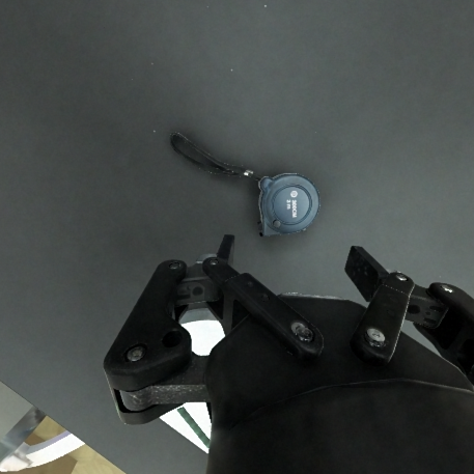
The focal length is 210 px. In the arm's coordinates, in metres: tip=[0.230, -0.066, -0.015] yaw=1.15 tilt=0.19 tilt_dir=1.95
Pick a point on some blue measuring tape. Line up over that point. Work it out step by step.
Blue measuring tape: pixel (285, 215)
Spot straight below the gripper: (273, 228)
Gap right in the image ≈ 0.011 m
Gap up in the image ≈ 0.016 m
Image right, in the arm's axes = (cos(yaw), sin(yaw)) = (cos(1.15), sin(1.15)) = (0.408, 0.913)
Image up, in the arm's axes = (-sin(yaw), cos(yaw)) = (-0.913, 0.408)
Move = gap right × image right + gap up × image up = 0.011 × (0.408, 0.913) + 0.016 × (-0.913, 0.408) = (-0.010, 0.017) m
Target = tip + move = (0.230, -0.066) + (-0.010, 0.017) = (0.220, -0.049) m
Length of the move = √((-0.010)² + 0.017²) = 0.01972 m
Lined up already (within 0.02 m)? 0.01972 < 0.02, so yes
